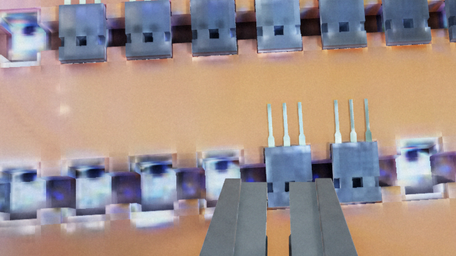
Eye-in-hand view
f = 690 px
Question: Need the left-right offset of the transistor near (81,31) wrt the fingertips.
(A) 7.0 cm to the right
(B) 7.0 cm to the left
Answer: (B) 7.0 cm to the left

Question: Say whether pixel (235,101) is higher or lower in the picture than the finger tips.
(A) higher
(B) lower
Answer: (A) higher

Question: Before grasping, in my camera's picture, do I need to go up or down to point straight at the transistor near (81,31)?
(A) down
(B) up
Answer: (B) up

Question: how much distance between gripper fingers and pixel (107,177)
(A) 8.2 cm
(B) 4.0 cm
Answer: (A) 8.2 cm

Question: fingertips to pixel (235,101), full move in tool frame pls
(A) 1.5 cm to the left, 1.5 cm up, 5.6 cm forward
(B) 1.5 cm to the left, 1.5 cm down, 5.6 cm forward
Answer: (A) 1.5 cm to the left, 1.5 cm up, 5.6 cm forward

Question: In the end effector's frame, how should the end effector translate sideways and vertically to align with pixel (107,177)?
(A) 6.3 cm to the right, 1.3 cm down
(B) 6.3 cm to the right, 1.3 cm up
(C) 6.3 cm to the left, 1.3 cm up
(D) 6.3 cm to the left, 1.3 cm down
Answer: (D) 6.3 cm to the left, 1.3 cm down

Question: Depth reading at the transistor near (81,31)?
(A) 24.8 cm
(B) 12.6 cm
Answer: (A) 24.8 cm

